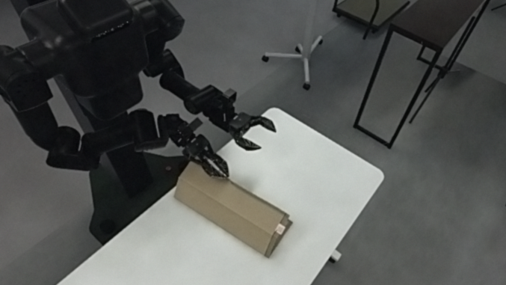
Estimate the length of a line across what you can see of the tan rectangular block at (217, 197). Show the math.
Physical size ≈ 41.9 cm
Endpoints: (181, 174), (281, 238)
Size in the image = √((281 - 181)² + (238 - 174)²) = 119 px
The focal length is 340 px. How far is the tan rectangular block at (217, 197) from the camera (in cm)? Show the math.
Distance from the camera = focal length · physical size / size in the image = 340 · 41.9 / 119 = 119.7 cm
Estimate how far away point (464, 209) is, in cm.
225.8
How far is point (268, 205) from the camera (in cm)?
112.4
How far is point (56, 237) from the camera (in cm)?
187.6
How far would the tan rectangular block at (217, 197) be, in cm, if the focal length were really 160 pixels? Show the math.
Distance from the camera = focal length · physical size / size in the image = 160 · 41.9 / 119 = 56.3 cm
